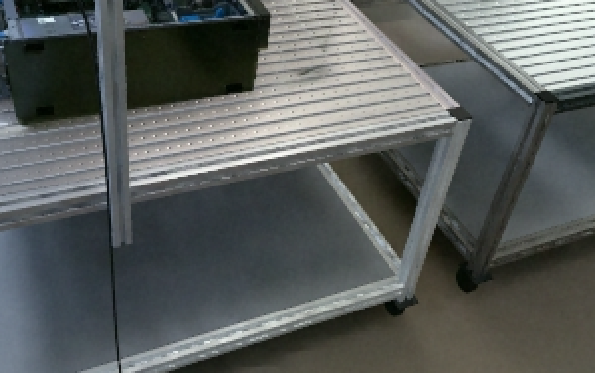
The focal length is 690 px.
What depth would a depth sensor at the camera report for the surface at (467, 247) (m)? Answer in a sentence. That's 1.85 m.
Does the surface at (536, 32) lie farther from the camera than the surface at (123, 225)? Yes
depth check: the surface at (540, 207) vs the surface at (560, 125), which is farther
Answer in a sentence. I'd go with the surface at (560, 125).
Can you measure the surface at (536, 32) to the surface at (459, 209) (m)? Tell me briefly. ~0.53 m
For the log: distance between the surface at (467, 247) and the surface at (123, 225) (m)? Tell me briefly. About 1.03 m apart.
